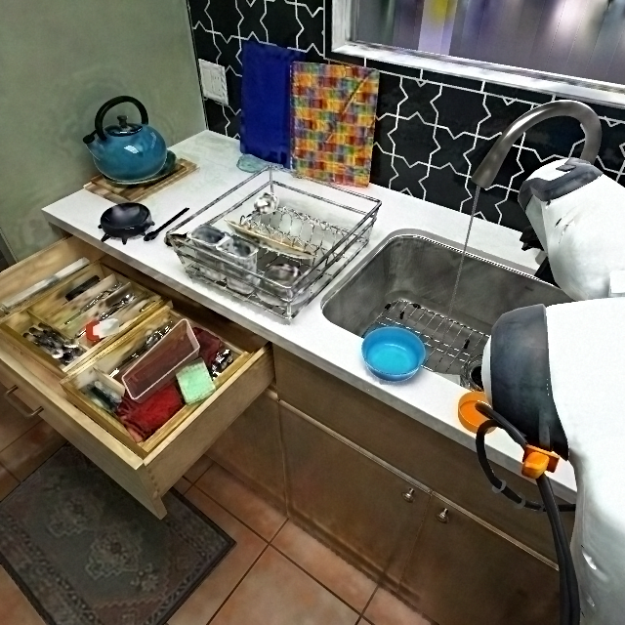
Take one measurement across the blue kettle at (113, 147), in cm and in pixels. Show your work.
Physical span ≈ 18.2 cm
Edge pixels: (93, 159), (150, 126)
Apparent span = √((150 - 93)² + (159 - 126)²) = 66 px
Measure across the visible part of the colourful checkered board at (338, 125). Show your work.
Physical span ≈ 23.9 cm
Edge pixels: (290, 121), (373, 128)
Apparent span = √((373 - 290)² + (128 - 121)²) = 83 px
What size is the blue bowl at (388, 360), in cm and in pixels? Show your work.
Physical span ≈ 11.5 cm
Edge pixels: (362, 354), (425, 354)
Apparent span = 425 - 362 = 63 px
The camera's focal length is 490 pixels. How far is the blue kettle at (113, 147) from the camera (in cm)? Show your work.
Distance from the camera = focal length × physical span / apparent span = 490 × 18.2 / 66 = 135.1 cm
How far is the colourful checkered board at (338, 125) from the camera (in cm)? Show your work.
Distance from the camera = focal length × physical span / apparent span = 490 × 23.9 / 83 = 141.1 cm
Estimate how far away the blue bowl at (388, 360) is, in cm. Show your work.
Distance from the camera = focal length × physical span / apparent span = 490 × 11.5 / 63 = 89.4 cm
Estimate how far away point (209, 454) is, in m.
1.737
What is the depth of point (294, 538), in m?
1.593
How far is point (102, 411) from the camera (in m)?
1.026
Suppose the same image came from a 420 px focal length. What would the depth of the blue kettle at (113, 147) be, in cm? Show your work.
Distance from the camera = focal length × physical span / apparent span = 420 × 18.2 / 66 = 115.8 cm
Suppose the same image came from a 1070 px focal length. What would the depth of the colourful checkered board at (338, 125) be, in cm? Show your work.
Distance from the camera = focal length × physical span / apparent span = 1070 × 23.9 / 83 = 308.1 cm
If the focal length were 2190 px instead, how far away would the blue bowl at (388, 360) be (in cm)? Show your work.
Distance from the camera = focal length × physical span / apparent span = 2190 × 11.5 / 63 = 399.8 cm
